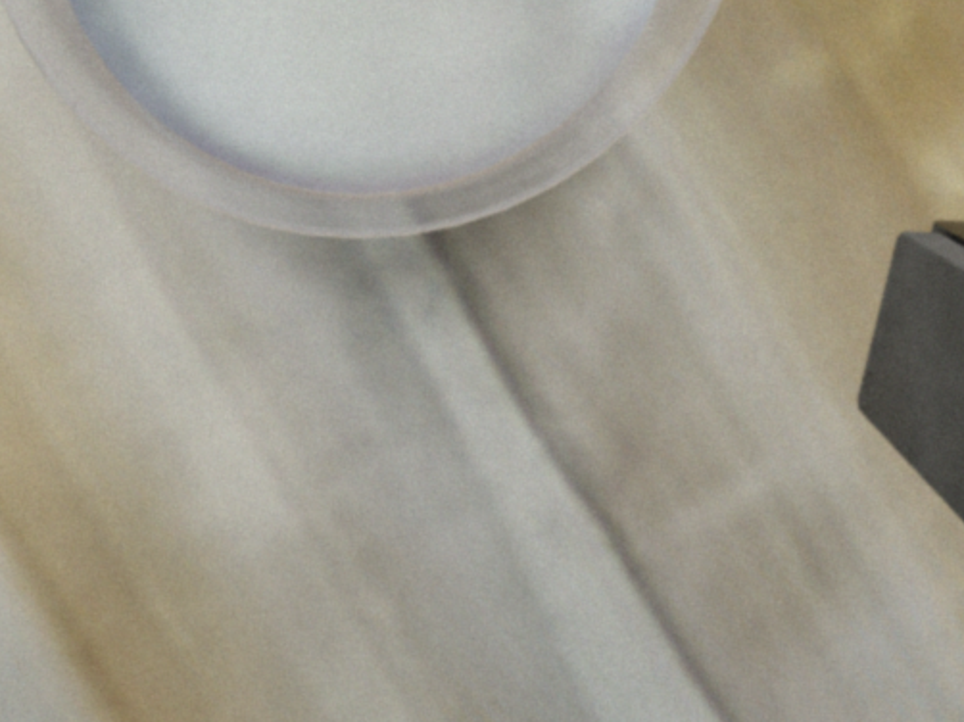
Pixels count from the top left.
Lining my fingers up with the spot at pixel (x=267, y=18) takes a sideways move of 1.5cm left.
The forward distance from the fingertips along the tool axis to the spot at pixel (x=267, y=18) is 3.9cm.
